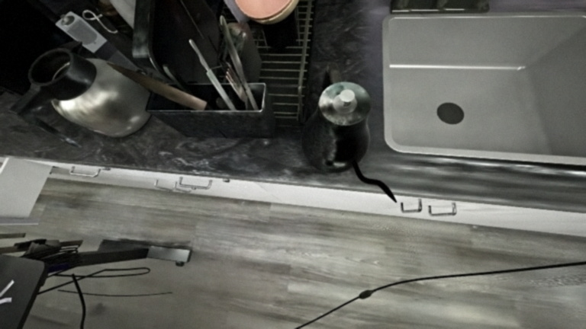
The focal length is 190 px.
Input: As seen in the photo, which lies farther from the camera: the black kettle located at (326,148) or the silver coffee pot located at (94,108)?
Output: the silver coffee pot
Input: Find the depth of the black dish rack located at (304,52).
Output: 33.8 centimeters
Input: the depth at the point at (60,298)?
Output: 123.0 centimeters
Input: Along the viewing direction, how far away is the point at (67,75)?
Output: 36.8 centimeters
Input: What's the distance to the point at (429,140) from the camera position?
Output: 59.1 centimeters
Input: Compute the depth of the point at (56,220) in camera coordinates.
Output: 139.0 centimeters
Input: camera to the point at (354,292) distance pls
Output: 109.2 centimeters
